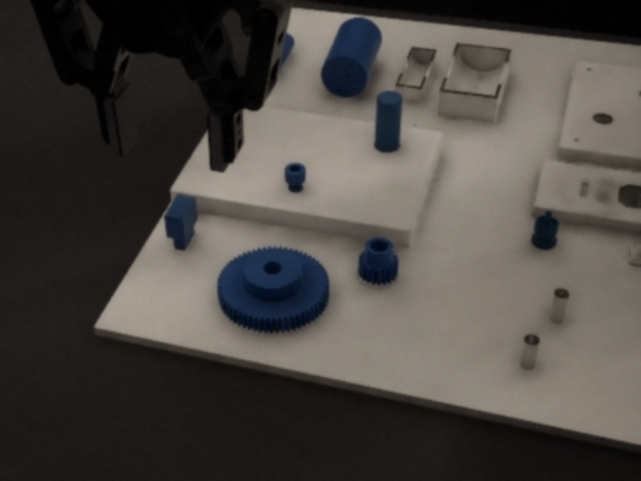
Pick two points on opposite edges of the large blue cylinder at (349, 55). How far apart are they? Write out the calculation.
True size ≈ 3.2 cm
Edges: (330, 48), (372, 65)
Size in the image = √((372 − 330)² + (65 − 48)²) = 45 px
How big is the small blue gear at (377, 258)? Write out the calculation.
True size ≈ 2.6 cm
Edges: (377, 237), (377, 284)
Size in the image = 284 − 237 = 47 px
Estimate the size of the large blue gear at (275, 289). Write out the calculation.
True size ≈ 6.2 cm
Edges: (218, 289), (329, 289)
Size in the image = 329 − 218 = 111 px
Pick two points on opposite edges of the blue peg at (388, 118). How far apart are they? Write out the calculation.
True size ≈ 3.9 cm
Edges: (386, 152), (390, 90)
Size in the image = √((390 − 386)² + (152 − 90)²) = 62 px
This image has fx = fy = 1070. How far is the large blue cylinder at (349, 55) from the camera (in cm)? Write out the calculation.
Depth = focal length × true size / size in the image = 1070 × 3.2 / 45 = 76.1 cm
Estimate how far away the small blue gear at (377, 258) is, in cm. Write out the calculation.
Depth = focal length × true size / size in the image = 1070 × 2.6 / 47 = 59.2 cm
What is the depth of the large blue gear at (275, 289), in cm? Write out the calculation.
Depth = focal length × true size / size in the image = 1070 × 6.2 / 111 = 59.8 cm
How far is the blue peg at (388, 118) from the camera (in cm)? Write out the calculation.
Depth = focal length × true size / size in the image = 1070 × 3.9 / 62 = 67.3 cm
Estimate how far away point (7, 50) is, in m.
0.85
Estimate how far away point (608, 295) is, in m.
0.59
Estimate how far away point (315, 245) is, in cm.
63.5
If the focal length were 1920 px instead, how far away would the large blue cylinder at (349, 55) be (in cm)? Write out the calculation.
Depth = focal length × true size / size in the image = 1920 × 3.2 / 45 = 136.5 cm
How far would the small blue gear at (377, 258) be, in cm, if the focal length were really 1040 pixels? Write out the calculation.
Depth = focal length × true size / size in the image = 1040 × 2.6 / 47 = 57.5 cm
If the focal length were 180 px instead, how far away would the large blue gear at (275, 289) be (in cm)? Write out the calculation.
Depth = focal length × true size / size in the image = 180 × 6.2 / 111 = 10.1 cm
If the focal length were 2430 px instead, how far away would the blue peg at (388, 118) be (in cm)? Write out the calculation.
Depth = focal length × true size / size in the image = 2430 × 3.9 / 62 = 152.9 cm
